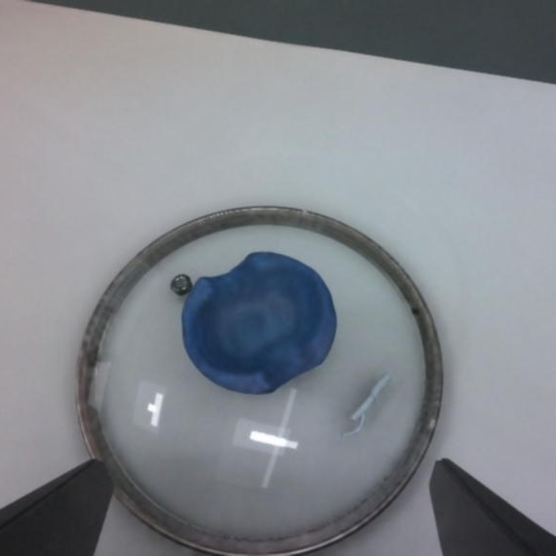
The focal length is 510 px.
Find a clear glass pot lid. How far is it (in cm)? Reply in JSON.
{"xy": [325, 386], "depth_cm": 22.0}
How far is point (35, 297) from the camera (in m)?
0.260
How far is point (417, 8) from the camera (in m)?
1.590
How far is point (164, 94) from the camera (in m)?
0.332
